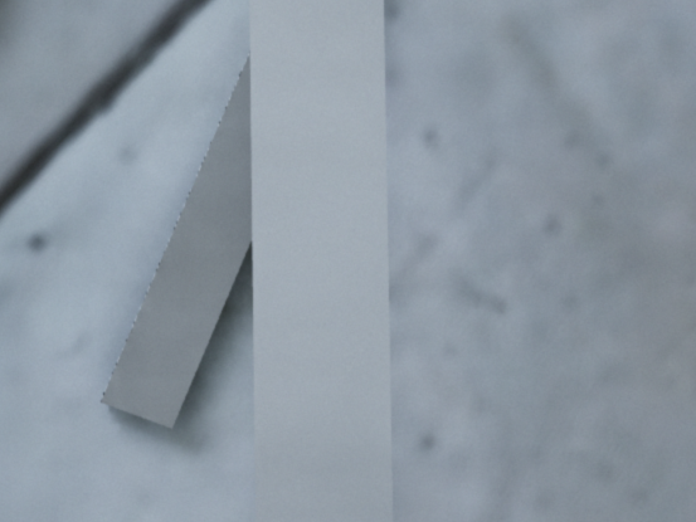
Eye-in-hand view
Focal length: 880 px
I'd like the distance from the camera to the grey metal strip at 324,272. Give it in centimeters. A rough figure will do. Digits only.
8
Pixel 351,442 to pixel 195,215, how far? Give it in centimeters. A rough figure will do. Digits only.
7
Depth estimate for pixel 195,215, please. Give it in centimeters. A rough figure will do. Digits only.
13
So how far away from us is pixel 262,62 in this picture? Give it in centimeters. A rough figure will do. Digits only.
8
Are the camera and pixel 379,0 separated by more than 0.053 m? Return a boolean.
True
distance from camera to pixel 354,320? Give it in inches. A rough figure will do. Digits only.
3
